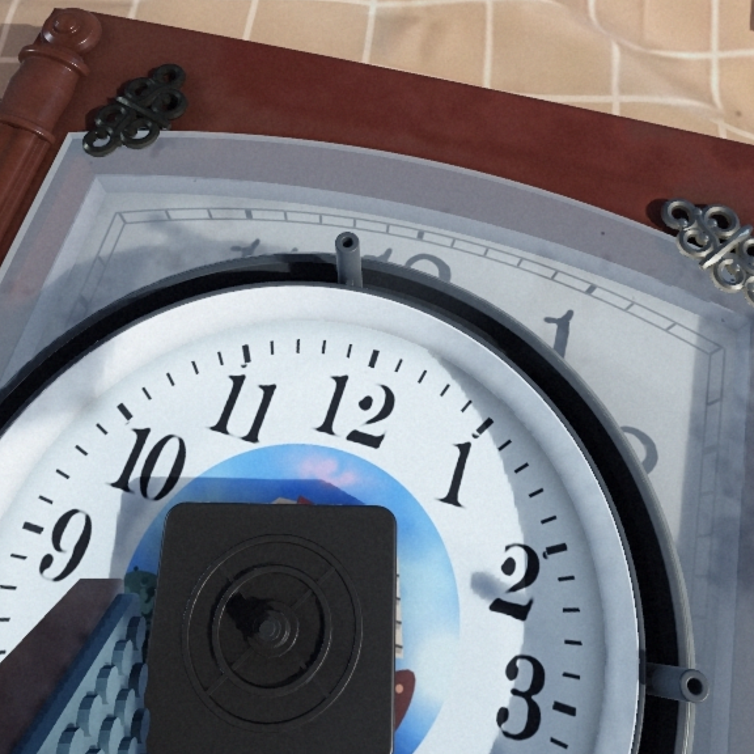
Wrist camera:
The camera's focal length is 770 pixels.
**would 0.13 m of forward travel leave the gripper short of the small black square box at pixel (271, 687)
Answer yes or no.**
No.

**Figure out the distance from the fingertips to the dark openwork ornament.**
Around 0.212 m to the dark openwork ornament.

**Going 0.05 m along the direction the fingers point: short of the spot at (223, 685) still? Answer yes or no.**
Yes.

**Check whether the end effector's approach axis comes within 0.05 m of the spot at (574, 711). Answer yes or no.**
No.

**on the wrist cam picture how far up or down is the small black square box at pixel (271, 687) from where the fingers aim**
You need 0.057 m down.

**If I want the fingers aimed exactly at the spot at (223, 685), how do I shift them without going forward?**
Move the gripper 0.045 m to the left and 0.057 m down.

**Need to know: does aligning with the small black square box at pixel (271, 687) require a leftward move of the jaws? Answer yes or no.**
Yes.

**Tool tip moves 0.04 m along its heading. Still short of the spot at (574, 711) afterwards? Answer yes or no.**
Yes.

